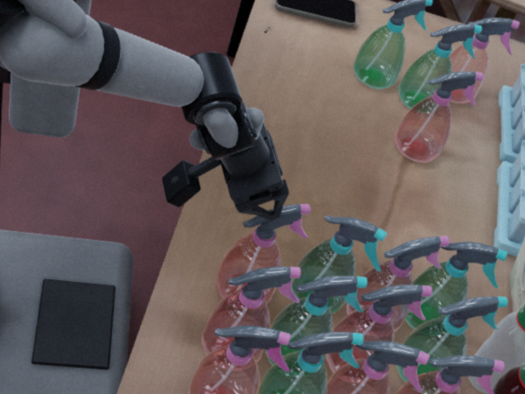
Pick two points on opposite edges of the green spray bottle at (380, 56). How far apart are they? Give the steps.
True size: about 8.5 cm
Edges: (360, 48), (402, 66)
Size in pixels = sqrt((402 - 360)^2 + (66 - 48)^2) = 46 px
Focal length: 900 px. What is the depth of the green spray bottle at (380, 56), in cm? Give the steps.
Depth = focal length * true size / size in pixels = 900 * 8.5 / 46 = 166.3 cm
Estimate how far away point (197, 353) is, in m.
1.230
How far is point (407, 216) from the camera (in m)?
1.506
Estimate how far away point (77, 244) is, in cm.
196.2
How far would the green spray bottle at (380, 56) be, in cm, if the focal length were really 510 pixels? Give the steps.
Depth = focal length * true size / size in pixels = 510 * 8.5 / 46 = 94.2 cm
